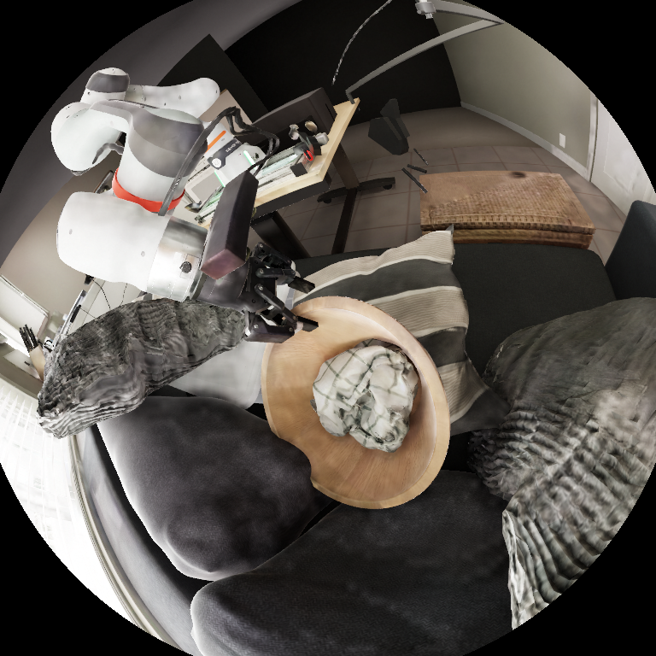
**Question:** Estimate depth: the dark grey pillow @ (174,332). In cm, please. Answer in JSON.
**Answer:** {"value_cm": 40.8}

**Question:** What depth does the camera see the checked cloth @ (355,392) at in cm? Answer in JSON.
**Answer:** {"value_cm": 35.9}

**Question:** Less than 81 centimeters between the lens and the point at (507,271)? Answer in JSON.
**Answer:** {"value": true}

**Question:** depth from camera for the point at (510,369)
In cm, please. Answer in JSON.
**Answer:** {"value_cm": 26.4}

